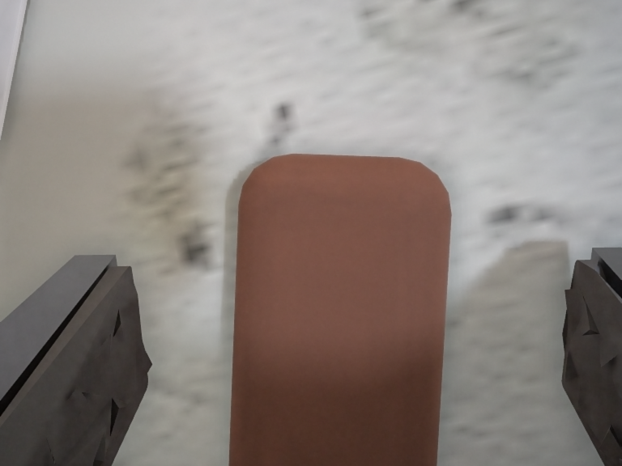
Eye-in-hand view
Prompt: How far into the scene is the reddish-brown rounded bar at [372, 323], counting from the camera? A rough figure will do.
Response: 7 cm

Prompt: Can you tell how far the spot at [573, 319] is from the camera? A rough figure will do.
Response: 7 cm

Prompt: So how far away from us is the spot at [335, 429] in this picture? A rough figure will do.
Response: 7 cm

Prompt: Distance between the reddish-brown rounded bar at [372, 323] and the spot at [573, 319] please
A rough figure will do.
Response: 2 cm

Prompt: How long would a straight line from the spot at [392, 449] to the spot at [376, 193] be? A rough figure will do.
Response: 3 cm

